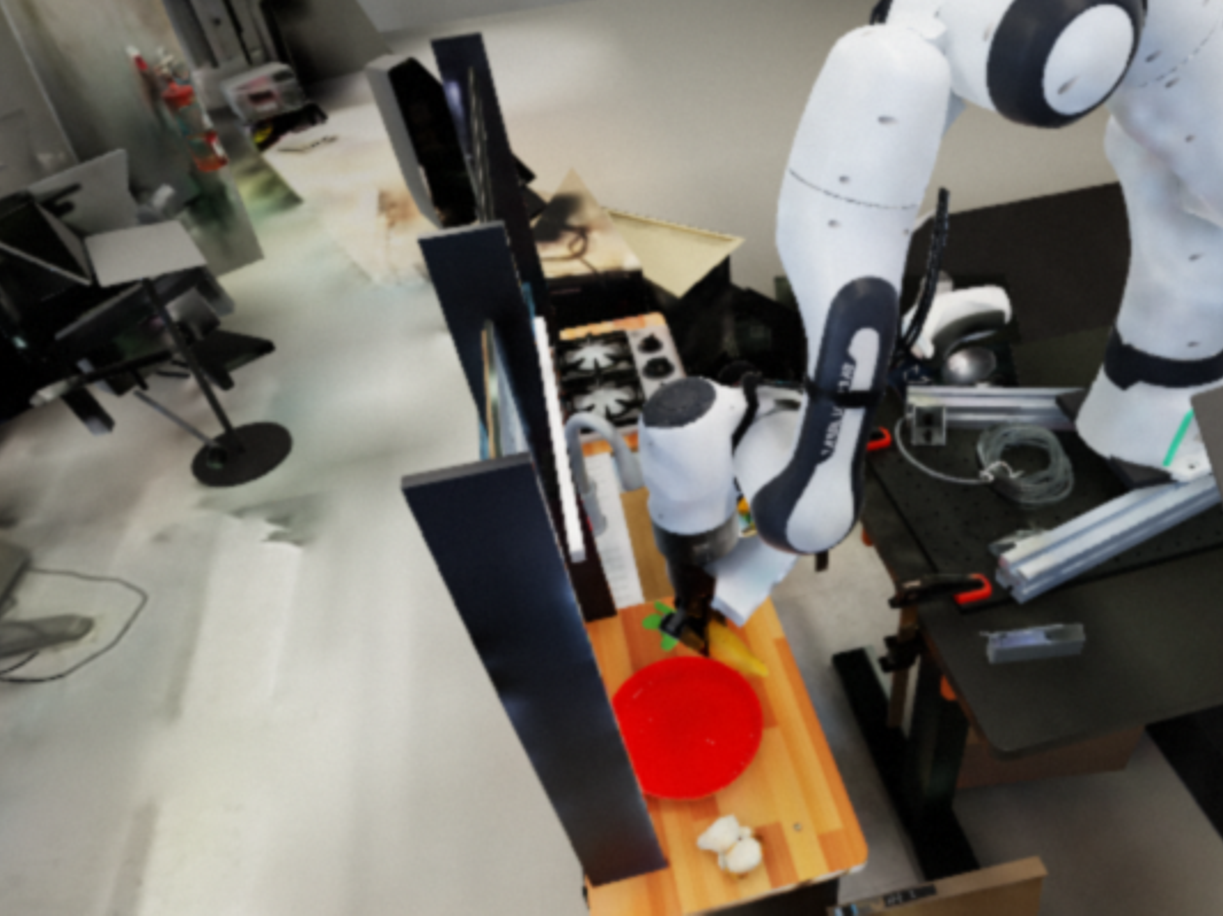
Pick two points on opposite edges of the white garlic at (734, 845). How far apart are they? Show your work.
Physical size ≈ 5.5 cm
Endpoints: (713, 824), (754, 865)
Apparent size = √((754 - 713)² + (865 - 824)²) = 58 px
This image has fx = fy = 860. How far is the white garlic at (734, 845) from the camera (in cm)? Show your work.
Distance = focal length · physical size / apparent size = 860 · 5.5 / 58 = 81.6 cm
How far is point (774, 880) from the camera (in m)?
0.857
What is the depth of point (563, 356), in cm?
154.5
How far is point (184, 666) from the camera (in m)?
1.839
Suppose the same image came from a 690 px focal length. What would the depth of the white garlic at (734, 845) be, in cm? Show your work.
Distance = focal length · physical size / apparent size = 690 · 5.5 / 58 = 65.4 cm
